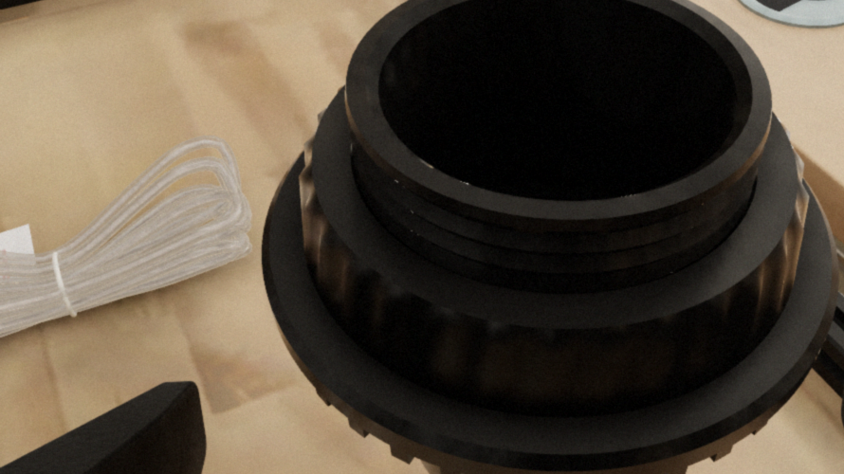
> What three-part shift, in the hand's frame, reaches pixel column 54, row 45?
left 215 millimeters, up 1 millimeter, forward 391 millimeters
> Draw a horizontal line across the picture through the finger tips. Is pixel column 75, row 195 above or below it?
above
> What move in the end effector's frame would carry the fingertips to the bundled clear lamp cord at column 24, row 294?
left 164 millimeters, down 67 millimeters, forward 207 millimeters
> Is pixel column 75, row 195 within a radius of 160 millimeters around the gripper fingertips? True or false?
false
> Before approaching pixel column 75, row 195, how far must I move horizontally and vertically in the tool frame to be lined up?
left 172 millimeters, down 51 millimeters
